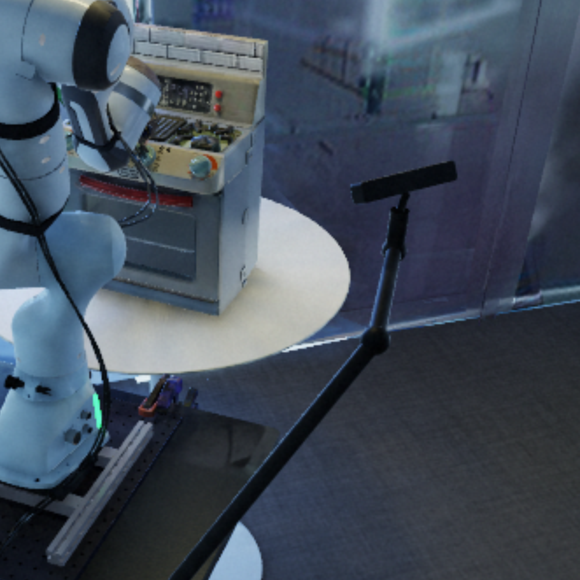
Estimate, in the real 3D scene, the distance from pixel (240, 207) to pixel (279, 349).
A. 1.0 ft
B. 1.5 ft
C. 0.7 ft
A.
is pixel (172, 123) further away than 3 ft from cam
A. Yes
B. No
A.
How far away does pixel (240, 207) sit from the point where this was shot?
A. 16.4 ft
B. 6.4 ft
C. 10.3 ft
B.
